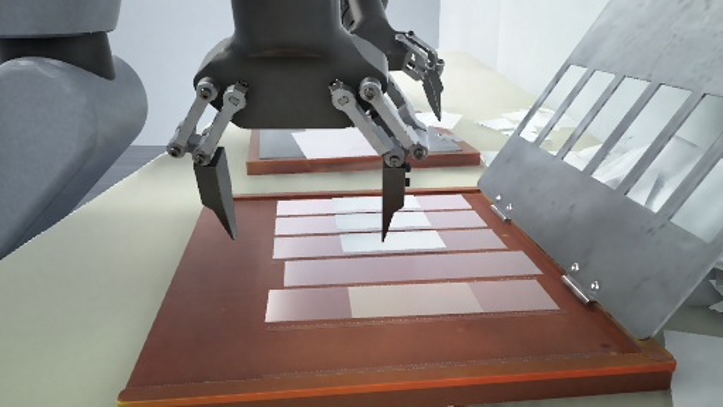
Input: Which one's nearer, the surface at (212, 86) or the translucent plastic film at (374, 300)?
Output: The surface at (212, 86)
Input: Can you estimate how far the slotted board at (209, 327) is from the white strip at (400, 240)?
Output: Roughly 0.167 m
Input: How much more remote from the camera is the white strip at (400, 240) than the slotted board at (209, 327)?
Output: Roughly 0.113 m
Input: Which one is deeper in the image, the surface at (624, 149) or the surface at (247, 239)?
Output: The surface at (624, 149)
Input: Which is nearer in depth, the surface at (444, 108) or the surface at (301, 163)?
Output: The surface at (301, 163)
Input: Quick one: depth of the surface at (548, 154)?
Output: Roughly 0.484 m
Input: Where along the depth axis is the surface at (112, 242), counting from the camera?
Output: Roughly 0.494 m
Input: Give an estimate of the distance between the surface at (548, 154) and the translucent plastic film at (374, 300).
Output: Roughly 0.210 m
